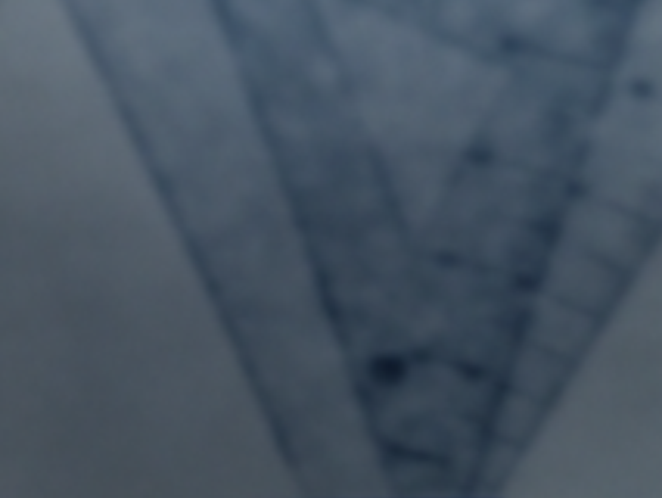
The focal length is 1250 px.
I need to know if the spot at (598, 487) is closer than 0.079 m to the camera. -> nope
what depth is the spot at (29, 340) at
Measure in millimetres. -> 112 mm
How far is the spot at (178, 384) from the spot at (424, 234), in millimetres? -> 26 mm
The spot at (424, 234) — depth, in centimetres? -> 10.6 cm
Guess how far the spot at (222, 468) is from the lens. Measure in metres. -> 0.117 m
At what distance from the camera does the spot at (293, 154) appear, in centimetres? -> 10.3 cm
